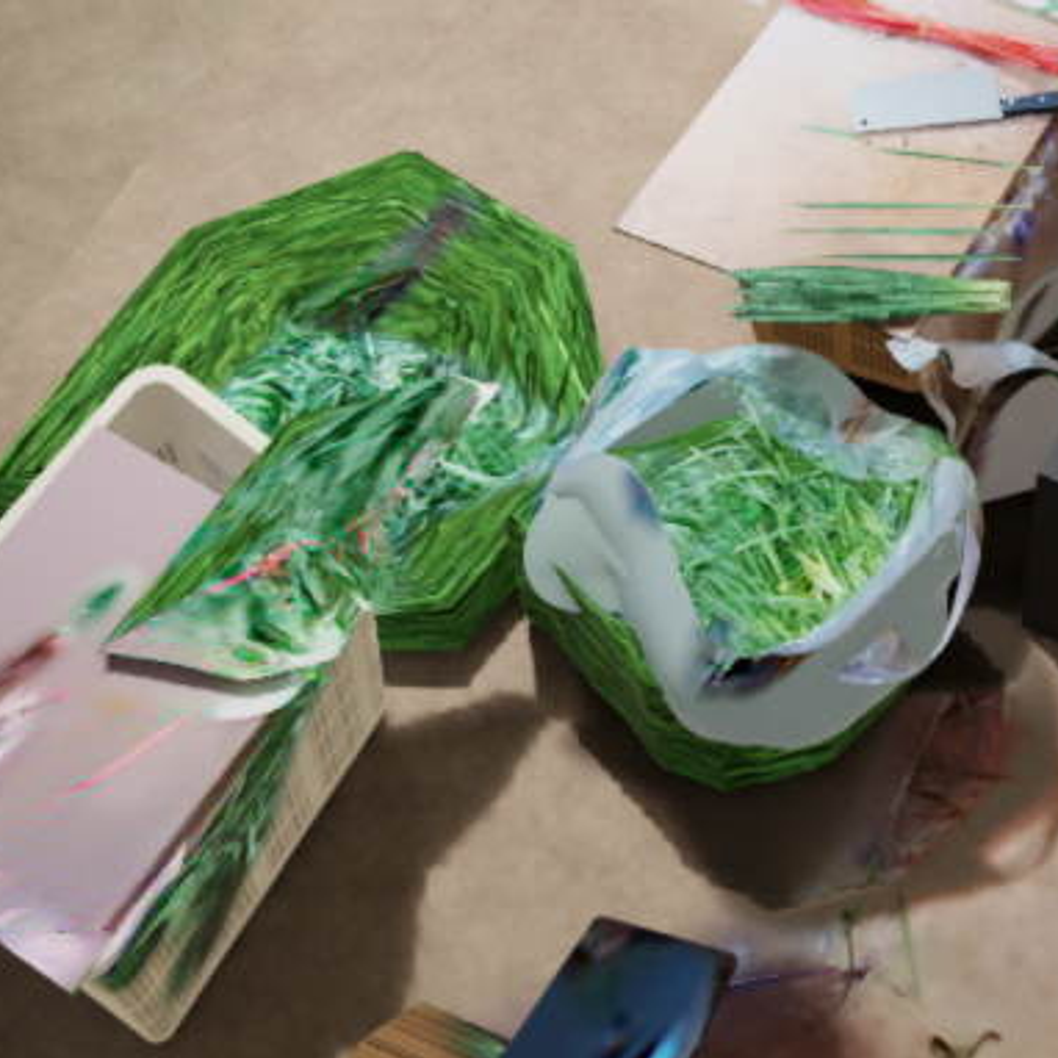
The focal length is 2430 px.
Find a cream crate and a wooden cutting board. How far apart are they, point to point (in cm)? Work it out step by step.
Cream crate: at (314, 749), depth ≈ 311.8 cm
Wooden cutting board: at (718, 206), depth ≈ 325.4 cm
Difference in the image plane ≈ 88.8 cm
Depth difference = 325.4 - 311.8 = 13.6 cm
Total distance = √(difference in the image plane² + depth difference²) = √(88.8² + 13.6²) = 89.8 cm
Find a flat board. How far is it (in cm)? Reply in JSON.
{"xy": [48, 732], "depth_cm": 287.6}
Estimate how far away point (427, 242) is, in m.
3.577
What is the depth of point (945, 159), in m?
3.261
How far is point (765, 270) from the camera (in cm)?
316.3
